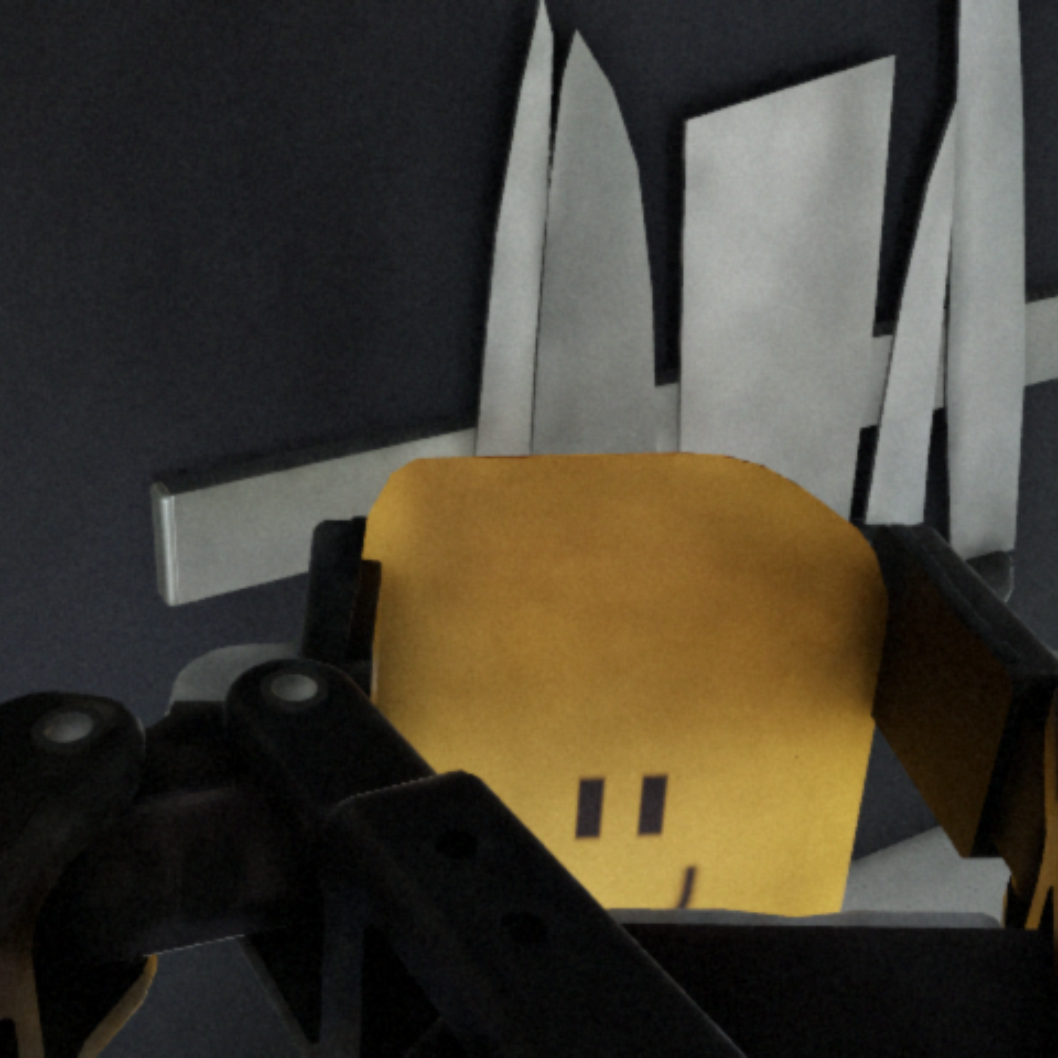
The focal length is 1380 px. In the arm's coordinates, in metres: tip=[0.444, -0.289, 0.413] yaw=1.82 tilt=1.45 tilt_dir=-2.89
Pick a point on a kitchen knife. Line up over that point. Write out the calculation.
Kitchen knife: at (887, 503)
Going straight down, the gripper lands: below the image
Gap right in the image ~ 0.158 m
Gap up in the image ~ 0.279 m
Image right, in the arm's axes = (cos(yaw), sin(yaw)) = (cos(1.82), sin(1.82)) = (-0.247, 0.969)
Image up, in the arm's axes = (-sin(yaw), cos(yaw)) = (-0.969, -0.247)
Move = gap right * image right + gap up * image up = 0.158 * (-0.247, 0.969) + 0.279 * (-0.969, -0.247) = (-0.309, 0.084) m
Goal = tip + move = (0.444, -0.289) + (-0.309, 0.084) = (0.135, -0.205) m
Distance to move = sqrt((-0.309)**2 + 0.084**2) = 0.320 m
Lined up before the move (within 0.02 m)? 0.320 >= 0.02, so no
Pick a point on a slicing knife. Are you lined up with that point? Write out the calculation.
Slicing knife: at (986, 530)
Going straight down, the gripper lands: below the image
Gap right in the image ~ 0.210 m
Gap up in the image ~ 0.306 m
Image right, in the arm's axes = (cos(yaw), sin(yaw)) = (cos(1.82), sin(1.82)) = (-0.247, 0.969)
Image up, in the arm's axes = (-sin(yaw), cos(yaw)) = (-0.969, -0.247)
Move = gap right * image right + gap up * image up = 0.210 * (-0.247, 0.969) + 0.306 * (-0.969, -0.247) = (-0.348, 0.128) m
Goal = tip + move = (0.444, -0.289) + (-0.348, 0.128) = (0.096, -0.161) m
Distance to move = sqrt((-0.348)**2 + 0.128**2) = 0.371 m
Lined up (within 0.02 m)? 0.371 >= 0.02, so no
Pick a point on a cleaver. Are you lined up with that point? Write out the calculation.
Cleaver: at (807, 252)
Going straight down, the gripper lands: below the image
Gap right in the image ~ 0.103 m
Gap up in the image ~ 0.250 m
Image right, in the arm's axes = (cos(yaw), sin(yaw)) = (cos(1.82), sin(1.82)) = (-0.247, 0.969)
Image up, in the arm's axes = (-sin(yaw), cos(yaw)) = (-0.969, -0.247)
Move = gap right * image right + gap up * image up = 0.103 * (-0.247, 0.969) + 0.250 * (-0.969, -0.247) = (-0.268, 0.038) m
Goal = tip + move = (0.444, -0.289) + (-0.268, 0.038) = (0.176, -0.251) m
Distance to move = sqrt((-0.268)**2 + 0.038**2) = 0.271 m
Lined up (within 0.02 m)? 0.271 >= 0.02, so no
